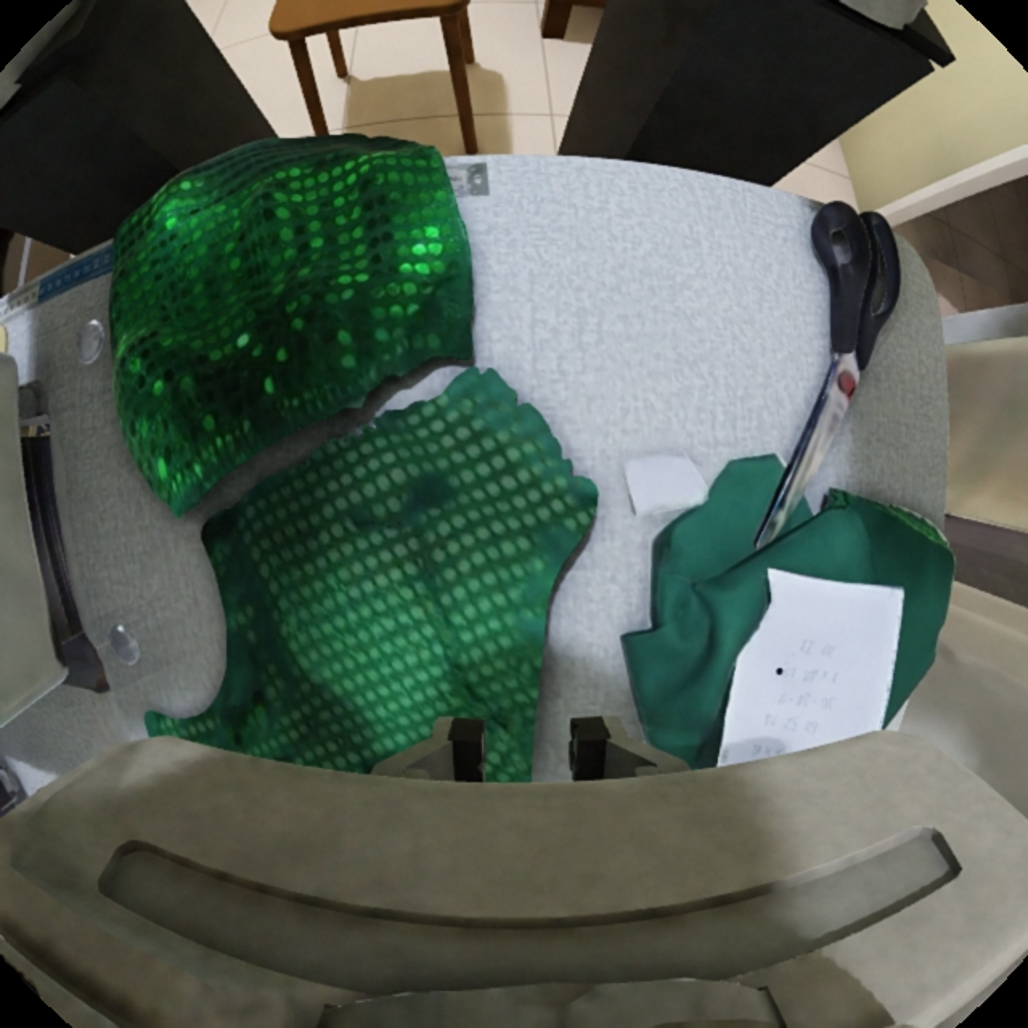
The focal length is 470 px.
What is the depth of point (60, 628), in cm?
19.3
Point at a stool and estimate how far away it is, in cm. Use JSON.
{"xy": [368, 13], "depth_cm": 38.3}
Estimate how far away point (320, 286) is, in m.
0.171
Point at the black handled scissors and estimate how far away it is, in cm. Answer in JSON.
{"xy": [848, 289], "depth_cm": 19.5}
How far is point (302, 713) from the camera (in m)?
0.209
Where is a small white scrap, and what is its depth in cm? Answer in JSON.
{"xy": [678, 473], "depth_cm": 21.3}
